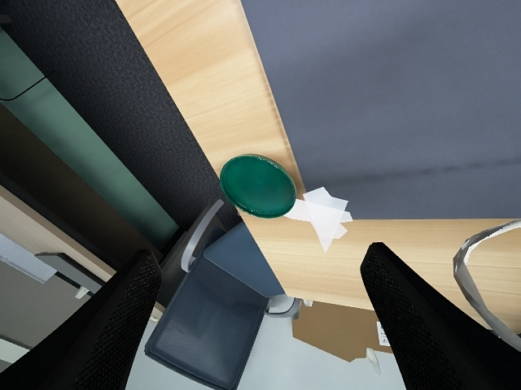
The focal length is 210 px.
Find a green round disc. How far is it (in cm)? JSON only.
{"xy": [276, 197], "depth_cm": 23.6}
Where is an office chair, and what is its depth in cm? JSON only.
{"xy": [185, 333], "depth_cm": 94.2}
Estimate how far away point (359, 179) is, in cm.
19.1
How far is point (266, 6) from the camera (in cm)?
13.3
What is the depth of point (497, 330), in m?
0.069
